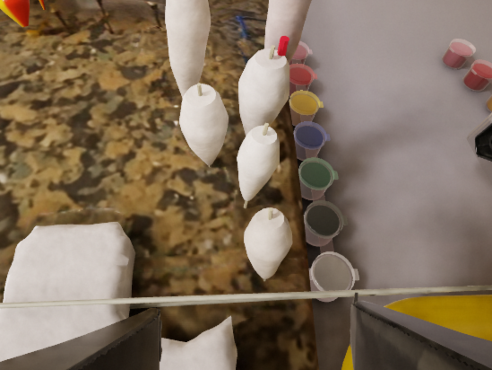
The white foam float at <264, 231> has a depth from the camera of 4.6 in.
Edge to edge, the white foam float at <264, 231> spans 0.7 in.
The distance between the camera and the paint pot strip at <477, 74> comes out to 12.1 in.
